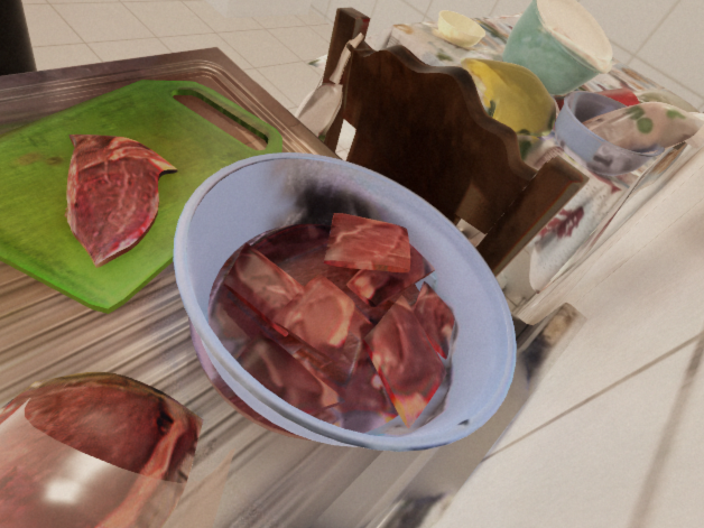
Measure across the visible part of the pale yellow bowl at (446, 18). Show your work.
Physical span ≈ 12.9 cm
Edge pixels: (438, 19), (479, 39)
Span in pixels = √((479 − 438)² + (39 − 19)²) = 46 px
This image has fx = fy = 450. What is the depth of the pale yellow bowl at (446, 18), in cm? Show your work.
Distance = focal length × physical span ÷ span in pixels = 450 × 12.9 ÷ 46 = 126.2 cm
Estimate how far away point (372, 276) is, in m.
0.363
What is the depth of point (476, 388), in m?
0.315
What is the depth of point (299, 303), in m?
0.320
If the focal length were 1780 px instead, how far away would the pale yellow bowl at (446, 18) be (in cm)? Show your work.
Distance = focal length × physical span ÷ span in pixels = 1780 × 12.9 ÷ 46 = 499.2 cm
